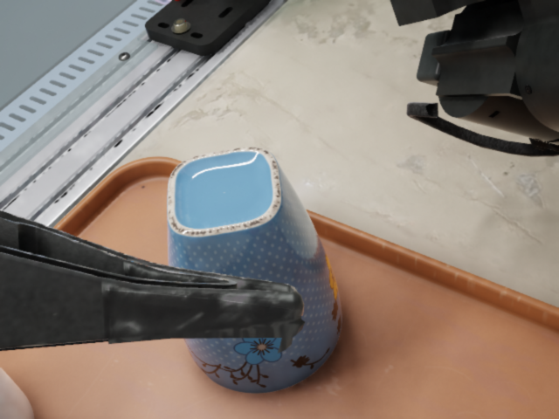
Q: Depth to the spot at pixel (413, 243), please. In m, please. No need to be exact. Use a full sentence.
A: Along the camera's viewing axis, the spot at pixel (413, 243) is 0.41 m out.
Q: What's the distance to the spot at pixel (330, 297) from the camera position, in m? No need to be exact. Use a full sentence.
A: The spot at pixel (330, 297) appears at a camera distance of 0.35 m.
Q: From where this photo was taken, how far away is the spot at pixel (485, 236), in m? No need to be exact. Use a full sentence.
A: The spot at pixel (485, 236) is at a depth of 0.41 m.
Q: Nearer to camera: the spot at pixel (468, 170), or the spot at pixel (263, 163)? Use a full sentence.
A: For the spot at pixel (468, 170) versus the spot at pixel (263, 163), closer to the camera is the spot at pixel (263, 163).
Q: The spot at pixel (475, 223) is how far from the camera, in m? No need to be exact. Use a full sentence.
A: The camera sees the spot at pixel (475, 223) at a depth of 0.41 m.
